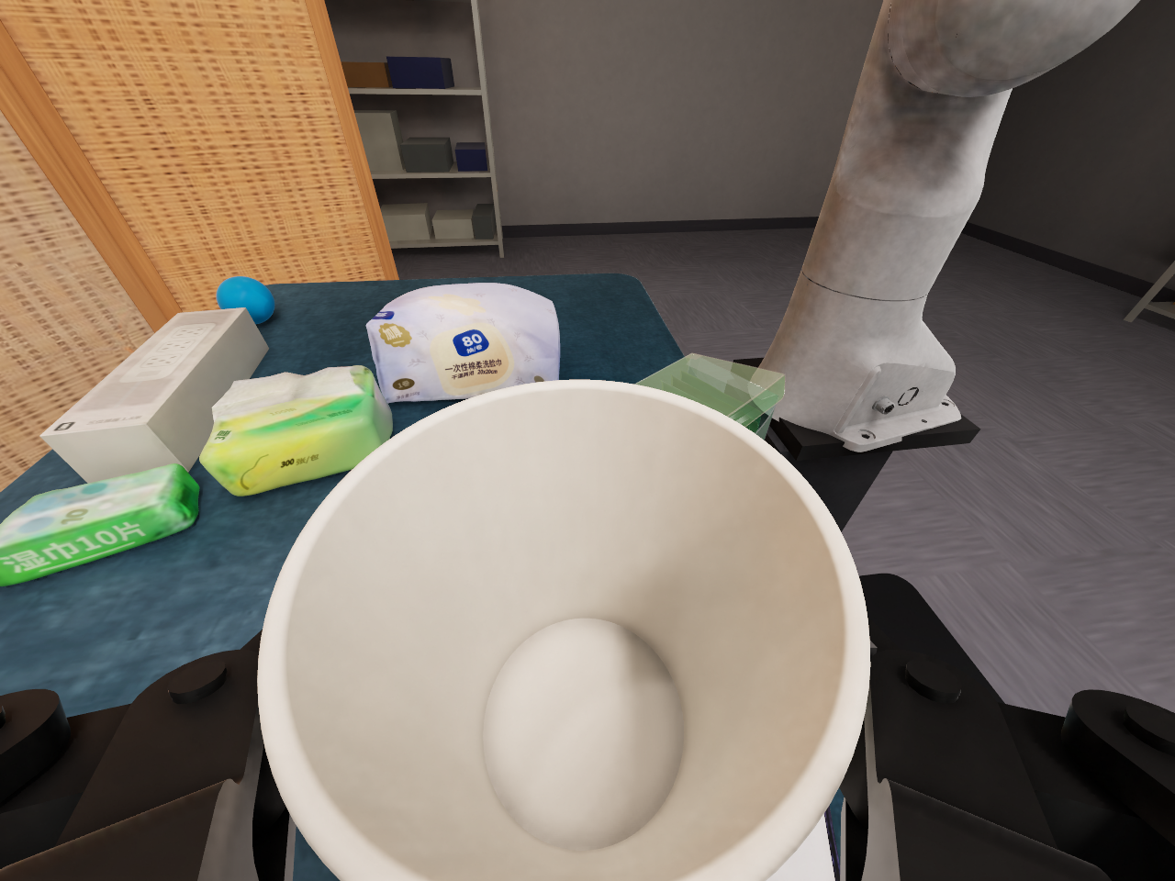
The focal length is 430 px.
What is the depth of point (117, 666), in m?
0.283
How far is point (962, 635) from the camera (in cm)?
108.3
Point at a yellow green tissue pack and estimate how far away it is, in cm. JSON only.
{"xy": [279, 433], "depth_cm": 37.8}
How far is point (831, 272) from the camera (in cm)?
38.5
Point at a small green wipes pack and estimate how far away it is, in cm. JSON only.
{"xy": [166, 491], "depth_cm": 35.8}
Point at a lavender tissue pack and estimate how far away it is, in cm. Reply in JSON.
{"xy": [414, 348], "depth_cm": 46.0}
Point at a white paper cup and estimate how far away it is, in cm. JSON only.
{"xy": [598, 600], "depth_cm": 12.5}
